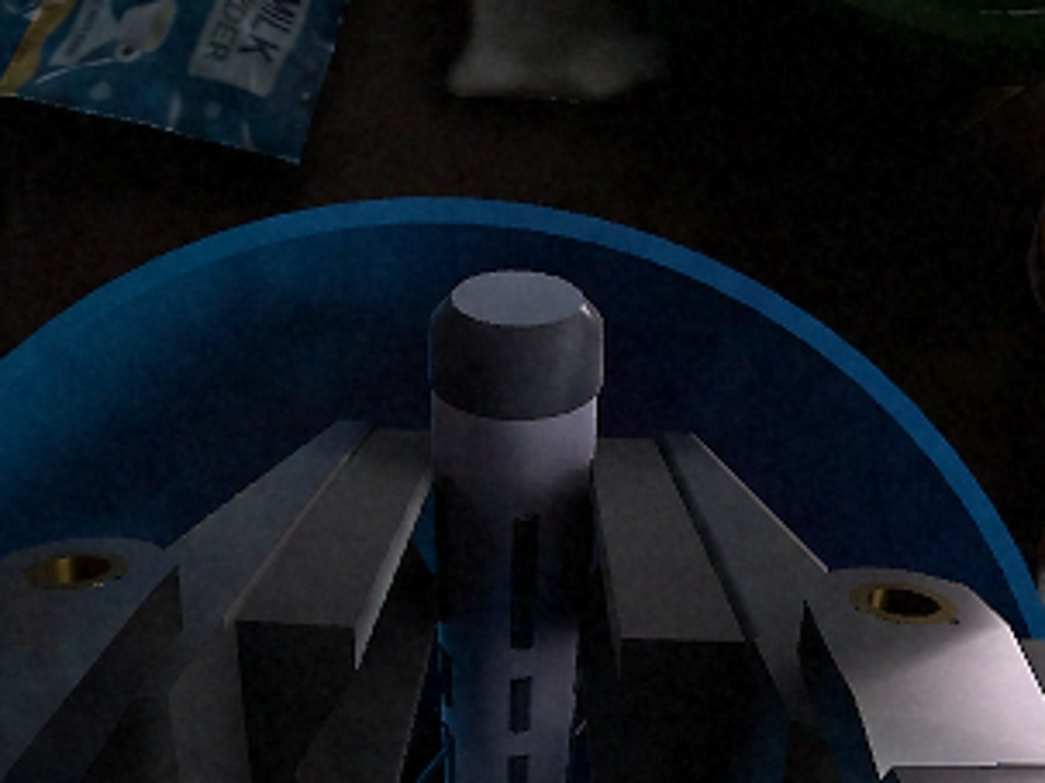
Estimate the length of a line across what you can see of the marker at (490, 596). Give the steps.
Actual size ≈ 1.7 cm
Edges: (434, 596), (585, 596)
Apparent size = 585 - 434 = 151 px
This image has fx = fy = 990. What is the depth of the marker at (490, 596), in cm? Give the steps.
Depth = focal length × actual size / apparent size = 990 × 1.7 / 151 = 11.1 cm
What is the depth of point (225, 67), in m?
0.254
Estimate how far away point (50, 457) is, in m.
0.104
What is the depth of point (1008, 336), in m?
0.306
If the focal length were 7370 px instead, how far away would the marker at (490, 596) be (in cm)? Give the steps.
Depth = focal length × actual size / apparent size = 7370 × 1.7 / 151 = 83.0 cm
